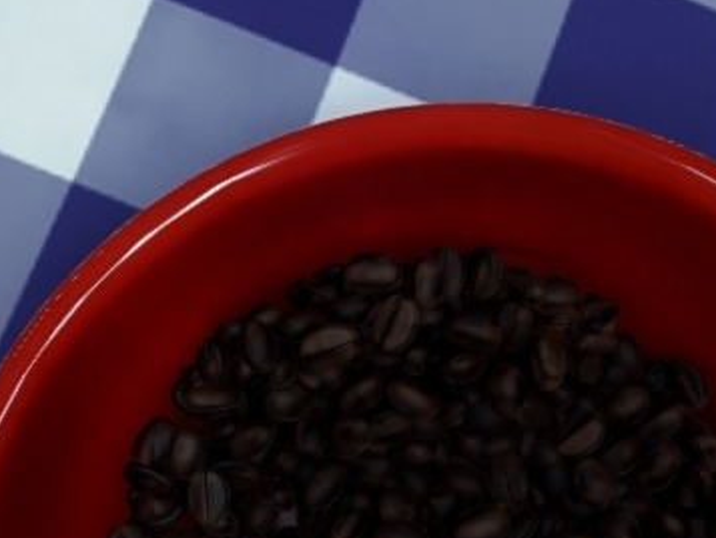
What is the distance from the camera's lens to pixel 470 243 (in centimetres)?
19.4

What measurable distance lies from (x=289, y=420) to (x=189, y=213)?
0.170 feet

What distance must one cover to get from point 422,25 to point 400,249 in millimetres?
52

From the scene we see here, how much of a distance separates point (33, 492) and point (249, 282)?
49 mm

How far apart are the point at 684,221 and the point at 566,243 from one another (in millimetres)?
27

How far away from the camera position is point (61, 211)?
216 millimetres

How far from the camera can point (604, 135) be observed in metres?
0.16

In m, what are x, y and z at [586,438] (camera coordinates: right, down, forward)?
(0.041, 0.030, 0.195)

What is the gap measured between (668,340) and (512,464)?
3.7 cm

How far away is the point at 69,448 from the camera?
0.578 feet

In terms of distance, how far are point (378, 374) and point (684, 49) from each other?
9.3cm

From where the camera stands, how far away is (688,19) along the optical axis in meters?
0.22

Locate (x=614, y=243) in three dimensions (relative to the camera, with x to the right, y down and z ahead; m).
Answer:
(0.044, -0.004, 0.184)

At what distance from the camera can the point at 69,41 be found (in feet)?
0.71

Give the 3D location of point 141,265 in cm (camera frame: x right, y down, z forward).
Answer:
(-3.3, -0.1, 16.0)

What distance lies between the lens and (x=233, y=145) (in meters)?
0.22

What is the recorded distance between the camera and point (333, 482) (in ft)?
0.64

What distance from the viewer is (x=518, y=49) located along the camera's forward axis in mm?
217
